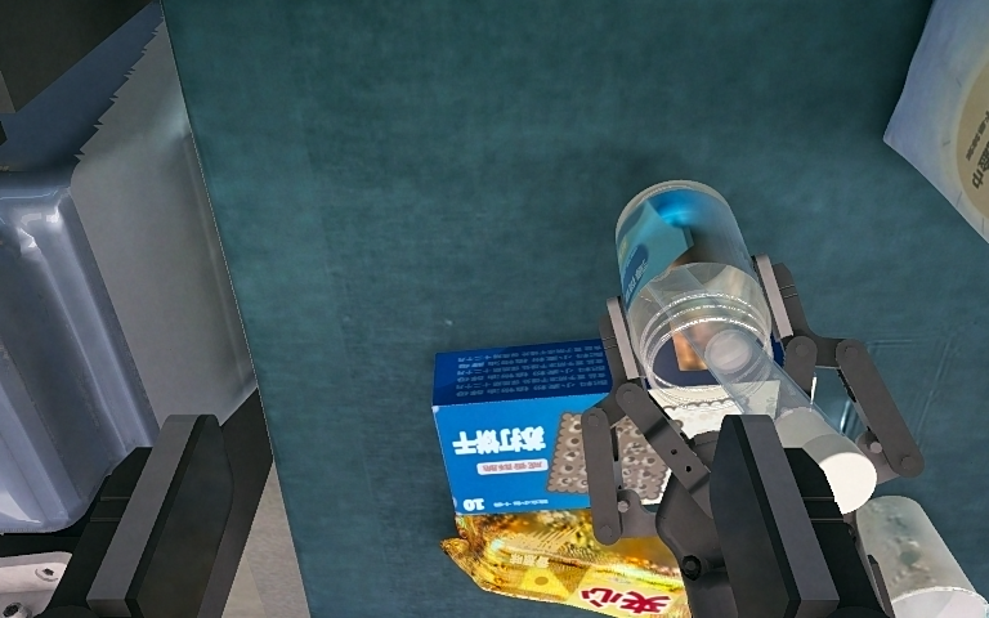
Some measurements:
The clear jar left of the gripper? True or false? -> False.
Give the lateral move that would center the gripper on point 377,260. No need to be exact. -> Left by 6 centimeters.
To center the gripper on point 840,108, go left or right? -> Right.
